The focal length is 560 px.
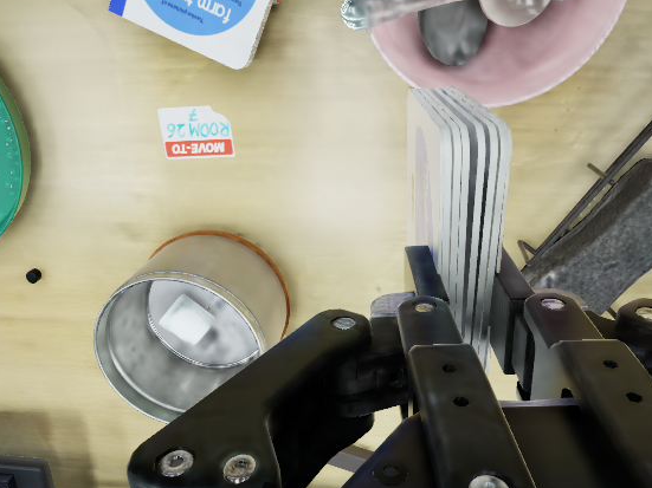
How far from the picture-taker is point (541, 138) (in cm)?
36.6

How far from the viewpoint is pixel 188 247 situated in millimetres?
384

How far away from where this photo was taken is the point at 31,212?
0.436m

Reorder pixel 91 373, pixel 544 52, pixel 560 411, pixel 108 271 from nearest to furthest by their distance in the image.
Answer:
pixel 560 411 < pixel 544 52 < pixel 108 271 < pixel 91 373

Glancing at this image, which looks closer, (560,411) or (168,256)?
(560,411)

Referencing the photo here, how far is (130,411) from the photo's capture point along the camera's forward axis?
0.497m

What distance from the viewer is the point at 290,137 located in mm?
388

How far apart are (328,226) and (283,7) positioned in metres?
0.148

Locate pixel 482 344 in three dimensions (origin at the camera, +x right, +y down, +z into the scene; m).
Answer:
(0.043, 0.028, 0.153)

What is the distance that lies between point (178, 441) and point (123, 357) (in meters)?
0.330

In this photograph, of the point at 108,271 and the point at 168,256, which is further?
the point at 108,271

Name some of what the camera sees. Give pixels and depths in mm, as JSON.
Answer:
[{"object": "black holder", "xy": [594, 192], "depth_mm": 321}, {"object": "white marshmallow", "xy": [194, 317], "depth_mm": 397}]

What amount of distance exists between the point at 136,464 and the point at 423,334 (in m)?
0.058

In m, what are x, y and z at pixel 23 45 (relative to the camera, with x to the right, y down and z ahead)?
(-0.206, -0.135, 0.389)

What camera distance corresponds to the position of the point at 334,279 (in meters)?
0.423

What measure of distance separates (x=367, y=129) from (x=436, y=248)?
243 mm

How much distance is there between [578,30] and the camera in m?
0.300

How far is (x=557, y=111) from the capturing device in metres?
0.358
